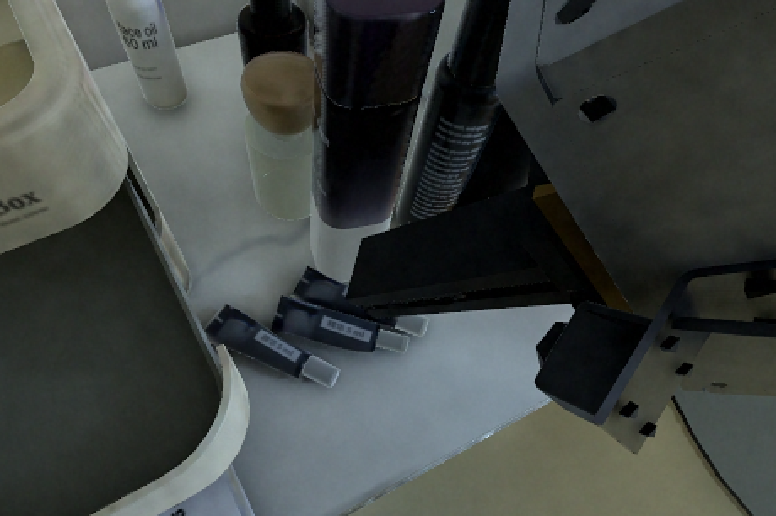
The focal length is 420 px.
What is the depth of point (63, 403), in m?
0.18
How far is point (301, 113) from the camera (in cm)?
22.6
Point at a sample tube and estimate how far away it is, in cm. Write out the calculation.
Location: (289, 309)
Endpoints: (275, 312), (375, 339)
Apparent size = √((375 - 275)² + (339 - 312)²) = 104 px
Real size ≈ 6.5 cm
Depth = focal length × real size / apparent size = 420 × 6.5 / 104 = 26.2 cm
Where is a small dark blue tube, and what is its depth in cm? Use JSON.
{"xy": [260, 349], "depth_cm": 25.0}
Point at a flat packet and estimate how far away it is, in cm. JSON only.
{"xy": [235, 481], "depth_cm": 20.3}
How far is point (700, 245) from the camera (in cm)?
7.8
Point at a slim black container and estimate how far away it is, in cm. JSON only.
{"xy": [449, 102], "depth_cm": 20.6}
